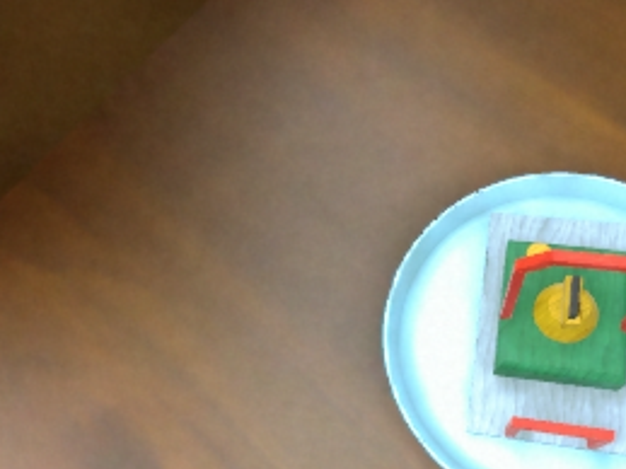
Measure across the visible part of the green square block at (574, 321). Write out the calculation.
True size: about 12.8 cm
Opposite edges: (561, 447), (586, 220)
Size in the image = sqrt((586 - 561)^2 + (447 - 220)^2) = 228 px
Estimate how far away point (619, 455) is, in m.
0.328
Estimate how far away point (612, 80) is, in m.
0.395
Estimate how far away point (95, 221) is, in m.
0.415
